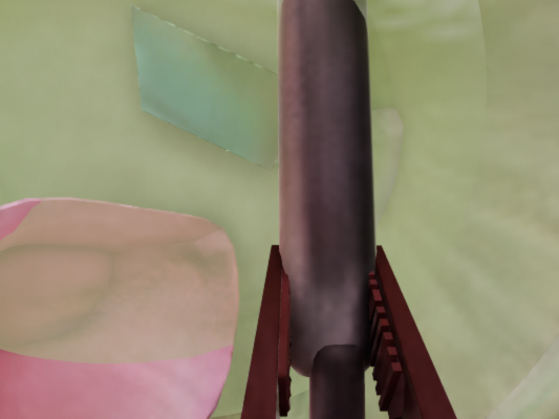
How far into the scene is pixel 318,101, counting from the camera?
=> Estimated at 10.1 centimeters.
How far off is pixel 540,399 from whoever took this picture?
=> The depth is 10.2 centimeters.
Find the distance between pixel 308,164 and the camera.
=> That's 9.8 centimeters.
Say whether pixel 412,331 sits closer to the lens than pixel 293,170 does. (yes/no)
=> Yes
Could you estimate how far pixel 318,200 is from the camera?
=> I'd say 9.6 centimeters.
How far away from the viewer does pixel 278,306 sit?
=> Maybe 8.6 centimeters.
